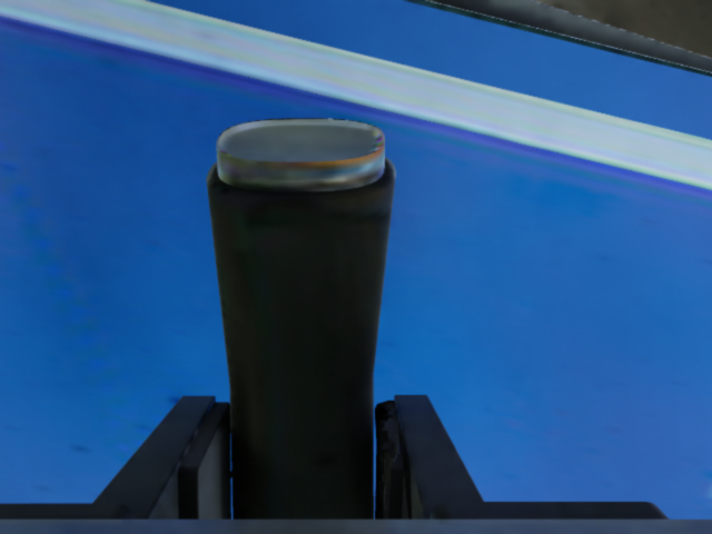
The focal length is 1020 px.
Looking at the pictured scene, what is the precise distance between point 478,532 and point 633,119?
0.557ft

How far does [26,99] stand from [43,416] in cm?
8.6

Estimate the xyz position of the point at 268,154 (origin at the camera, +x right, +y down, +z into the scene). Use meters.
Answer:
(-0.015, -0.019, 0.175)

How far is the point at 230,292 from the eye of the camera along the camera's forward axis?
17.4 centimetres

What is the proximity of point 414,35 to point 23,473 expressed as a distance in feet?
0.518

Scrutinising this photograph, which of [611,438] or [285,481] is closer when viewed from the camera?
[285,481]

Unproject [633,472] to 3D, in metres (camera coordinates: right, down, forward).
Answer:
(0.076, 0.056, 0.282)

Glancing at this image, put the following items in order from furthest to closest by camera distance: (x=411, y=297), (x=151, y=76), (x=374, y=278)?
(x=411, y=297)
(x=151, y=76)
(x=374, y=278)

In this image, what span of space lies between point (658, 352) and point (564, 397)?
0.089ft

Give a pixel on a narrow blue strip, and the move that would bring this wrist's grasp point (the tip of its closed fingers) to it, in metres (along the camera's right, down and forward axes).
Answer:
[537,65], offset (0.053, -0.088, 0.046)

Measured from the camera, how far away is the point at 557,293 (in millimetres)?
265

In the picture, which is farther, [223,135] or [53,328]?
[53,328]

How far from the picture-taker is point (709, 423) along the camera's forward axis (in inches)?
10.94

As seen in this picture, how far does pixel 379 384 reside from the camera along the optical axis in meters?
0.272

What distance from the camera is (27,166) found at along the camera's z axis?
9.88 inches

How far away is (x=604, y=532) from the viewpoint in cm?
10.2

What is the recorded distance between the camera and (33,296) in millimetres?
262

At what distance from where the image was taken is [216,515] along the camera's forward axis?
17.5cm
